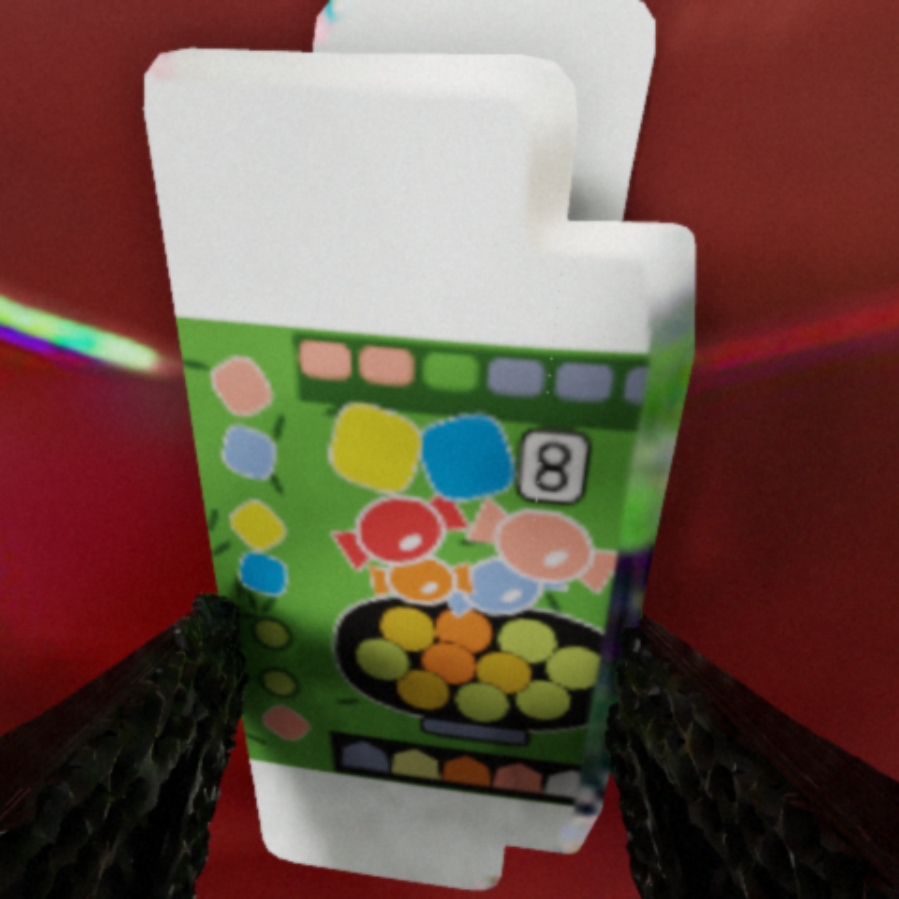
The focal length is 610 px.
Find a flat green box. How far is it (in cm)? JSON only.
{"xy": [469, 607], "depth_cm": 8.7}
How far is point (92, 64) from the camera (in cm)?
8.4
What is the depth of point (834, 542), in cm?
12.4
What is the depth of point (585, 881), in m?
0.197
